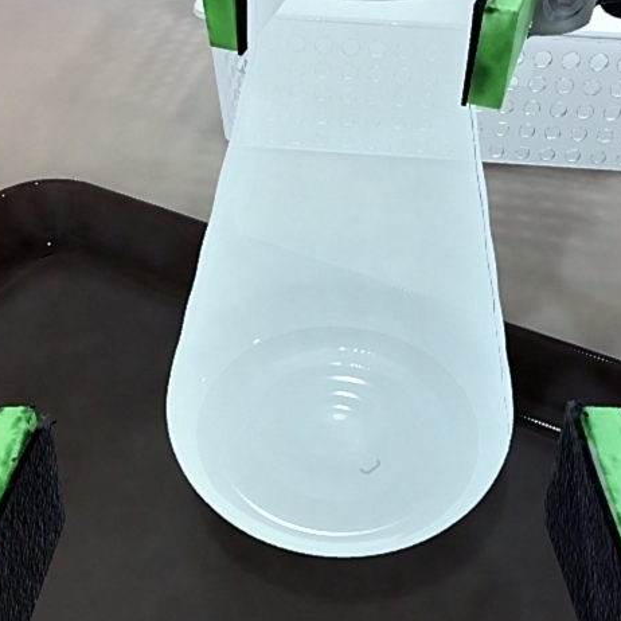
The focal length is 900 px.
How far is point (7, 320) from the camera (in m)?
0.360
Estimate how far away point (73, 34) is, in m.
0.538
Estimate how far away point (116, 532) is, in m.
0.289
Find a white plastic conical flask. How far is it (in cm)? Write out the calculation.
Position in the image: (359, 339)
Endpoints: (199, 258), (495, 270)
Size in the image = √((495 - 199)² + (270 - 258)²) = 296 px
Physical size ≈ 7.3 cm
Depth = focal length × physical size / size in the image = 900 × 7.3 / 296 = 22.2 cm
